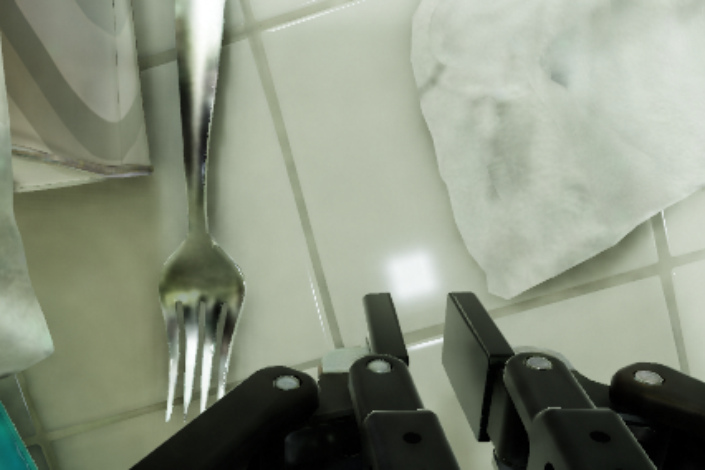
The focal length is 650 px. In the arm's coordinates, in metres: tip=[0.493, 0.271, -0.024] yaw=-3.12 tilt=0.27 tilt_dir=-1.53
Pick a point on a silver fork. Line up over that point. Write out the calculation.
Silver fork: pixel (202, 19)
Going straight down, the gripper lands at: (391, 298)
Error right in the picture: about -0.060 m
Error up in the picture: about 0.088 m
Picture right, in the arm's axes = (cos(yaw), sin(yaw)) = (cos(-3.12), sin(-3.12)) = (-1.000, -0.022)
Picture up, in the arm's axes = (-sin(yaw), cos(yaw)) = (0.022, -1.000)
Move = error right * picture right + error up * picture up = -0.060 * (-1.000, -0.022) + 0.088 * (0.022, -1.000) = (0.062, -0.087) m
Target = tip + move = (0.493, 0.271) + (0.062, -0.087) = (0.555, 0.184) m
Length of the move = sqrt(0.062^2 + (-0.087)^2) = 0.107 m
Lined up to begin with (within 0.02 m)? 0.107 >= 0.02, so no
